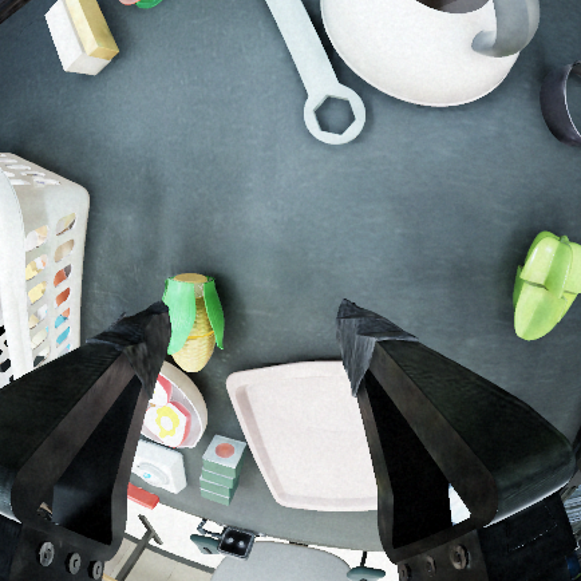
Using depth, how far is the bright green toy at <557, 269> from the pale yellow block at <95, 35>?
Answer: 347 millimeters
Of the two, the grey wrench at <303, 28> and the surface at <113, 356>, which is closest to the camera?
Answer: the surface at <113, 356>
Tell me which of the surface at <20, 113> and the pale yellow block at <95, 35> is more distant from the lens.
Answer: the surface at <20, 113>
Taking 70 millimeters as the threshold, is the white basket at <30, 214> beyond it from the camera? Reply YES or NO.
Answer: YES
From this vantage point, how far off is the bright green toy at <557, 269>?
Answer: 156 millimeters
